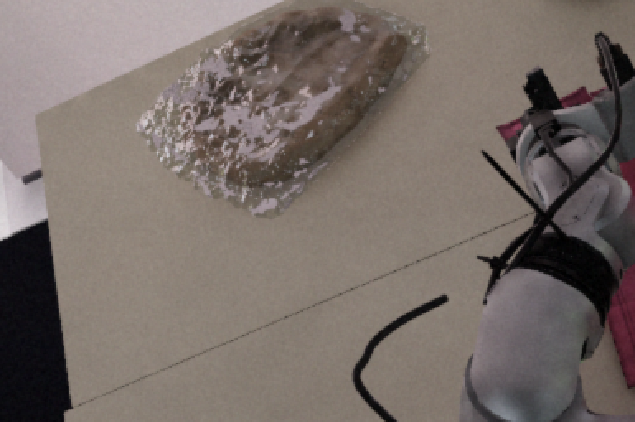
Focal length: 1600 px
Give me the depth of the clear plastic package. Give it in metres.
About 1.60 meters from the camera.
So how long's the clear plastic package, in metres?
0.25 meters or so.
